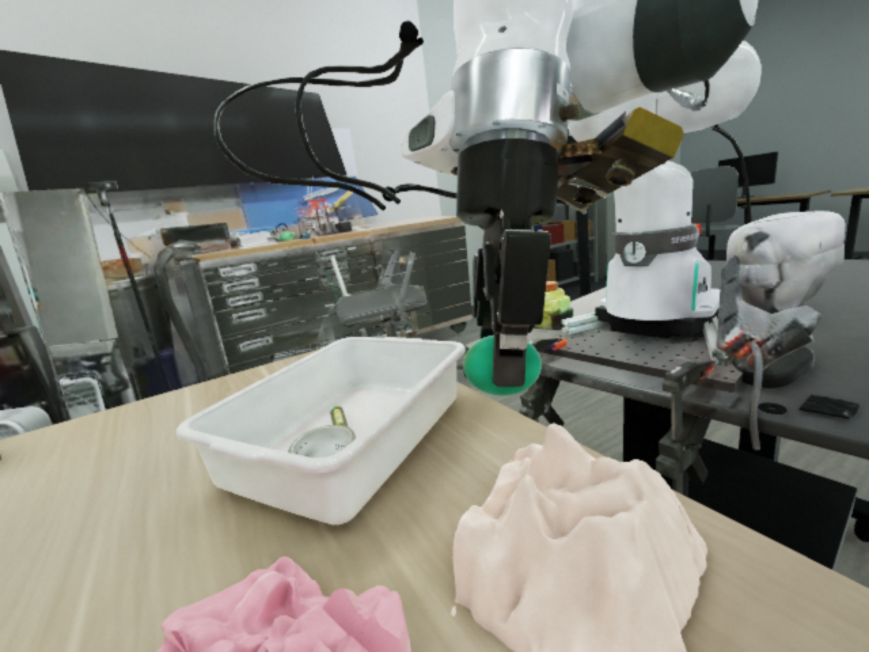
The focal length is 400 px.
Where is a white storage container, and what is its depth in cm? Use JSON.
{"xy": [394, 375], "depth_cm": 74.5}
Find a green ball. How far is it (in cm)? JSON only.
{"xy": [482, 361], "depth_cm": 29.1}
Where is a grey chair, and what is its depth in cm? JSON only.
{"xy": [408, 300], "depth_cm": 208.4}
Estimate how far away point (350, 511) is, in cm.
43.0
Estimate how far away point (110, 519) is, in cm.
49.4
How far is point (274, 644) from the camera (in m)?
0.241
